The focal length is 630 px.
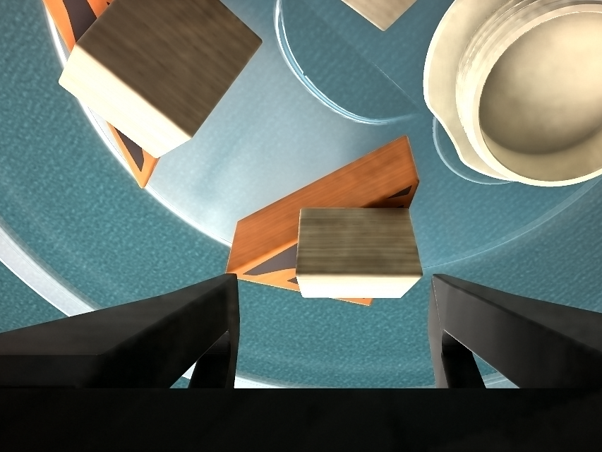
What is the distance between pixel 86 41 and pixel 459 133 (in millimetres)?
100

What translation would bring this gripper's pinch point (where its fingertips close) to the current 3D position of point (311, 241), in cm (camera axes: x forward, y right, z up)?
(0.8, -0.5, 1.3)

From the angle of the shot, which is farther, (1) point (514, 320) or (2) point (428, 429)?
(1) point (514, 320)

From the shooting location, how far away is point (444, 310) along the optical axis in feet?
0.39

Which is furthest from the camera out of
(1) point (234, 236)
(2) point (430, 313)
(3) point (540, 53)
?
(1) point (234, 236)

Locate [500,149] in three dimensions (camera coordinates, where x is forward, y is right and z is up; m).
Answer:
(0.166, 0.053, 0.020)

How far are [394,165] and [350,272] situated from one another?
43mm

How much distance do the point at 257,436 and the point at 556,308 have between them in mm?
53

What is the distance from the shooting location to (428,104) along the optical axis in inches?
6.64

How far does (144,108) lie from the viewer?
4.97 inches

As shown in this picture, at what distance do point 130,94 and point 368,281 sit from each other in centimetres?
6.4

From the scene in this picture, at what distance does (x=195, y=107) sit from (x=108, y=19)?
0.02 meters

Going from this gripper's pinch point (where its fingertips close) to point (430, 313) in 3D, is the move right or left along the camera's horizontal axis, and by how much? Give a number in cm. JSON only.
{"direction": "right", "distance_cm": 2.1}

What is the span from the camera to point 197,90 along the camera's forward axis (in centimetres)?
12.8

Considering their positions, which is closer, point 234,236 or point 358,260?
point 358,260

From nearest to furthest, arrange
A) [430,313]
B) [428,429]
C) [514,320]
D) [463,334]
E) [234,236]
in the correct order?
[428,429]
[514,320]
[463,334]
[430,313]
[234,236]

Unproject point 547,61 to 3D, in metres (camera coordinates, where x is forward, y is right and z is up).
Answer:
(0.157, 0.063, 0.042)

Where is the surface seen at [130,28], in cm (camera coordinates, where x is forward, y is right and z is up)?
(12.3, -3.3, 3.8)

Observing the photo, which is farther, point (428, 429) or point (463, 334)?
point (463, 334)

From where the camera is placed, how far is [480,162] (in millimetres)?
177

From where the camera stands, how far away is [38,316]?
0.733 ft

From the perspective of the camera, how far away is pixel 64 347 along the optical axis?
0.209 feet

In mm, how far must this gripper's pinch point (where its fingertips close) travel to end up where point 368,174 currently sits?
47

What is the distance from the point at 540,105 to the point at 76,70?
114mm

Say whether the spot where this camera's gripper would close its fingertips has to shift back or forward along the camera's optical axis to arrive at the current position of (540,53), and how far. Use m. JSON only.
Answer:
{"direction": "forward", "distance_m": 0.020}

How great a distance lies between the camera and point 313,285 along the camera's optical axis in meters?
0.15

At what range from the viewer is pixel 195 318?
95 millimetres
